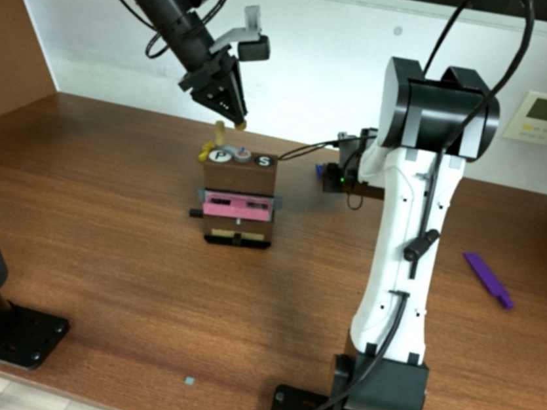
1. Which one is more in the foreground, the surface at 8,35 or the surface at 403,388? Reply in plain English.
Pretty sure it's the surface at 403,388.
2. what's the real distance the drawer at 234,234 to the surface at 408,212
A rough figure will do. Reply in plain English.
Roughly 0.40 m in a straight line.
3. does the pink open-top container at 233,210 sit further than 0.43 m away from the lens
yes
4. What is the distance between the camera and the drawer at 234,234? A rough figure will do. Reply in plain English.
Somewhere near 0.63 m.
5. Please compute the straight-line distance between the purple slab at 471,259 and the crank at 220,126. A rough figure will do. Reply in plain English.
Approximately 0.58 m.
6. How much is the distance from the pink open-top container at 233,210 to the surface at 247,204? A rough figure will do. Reply in plain English.
approx 0.08 m
